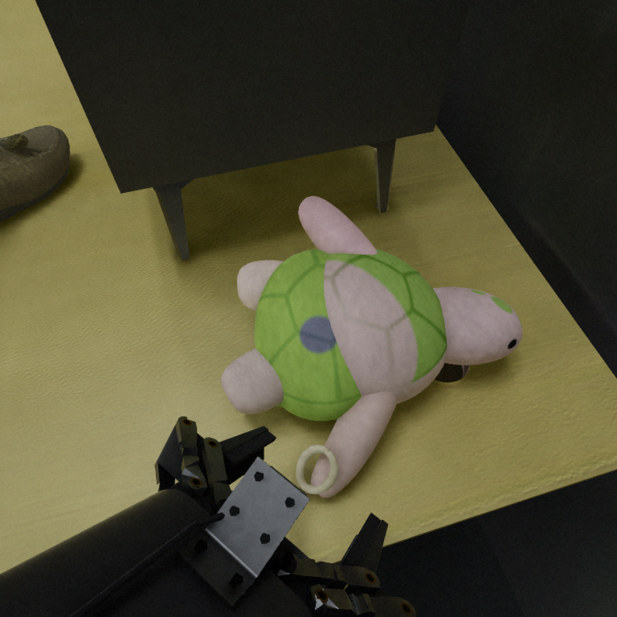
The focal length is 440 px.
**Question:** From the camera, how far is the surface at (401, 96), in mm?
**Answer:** 409 mm

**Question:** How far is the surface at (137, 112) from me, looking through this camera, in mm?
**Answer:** 344 mm

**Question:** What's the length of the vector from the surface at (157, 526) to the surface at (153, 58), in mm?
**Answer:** 306 mm

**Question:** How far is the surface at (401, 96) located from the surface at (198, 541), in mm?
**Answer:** 394 mm

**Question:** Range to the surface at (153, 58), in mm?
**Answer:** 316 mm

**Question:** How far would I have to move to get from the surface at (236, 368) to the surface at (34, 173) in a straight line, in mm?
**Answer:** 374 mm

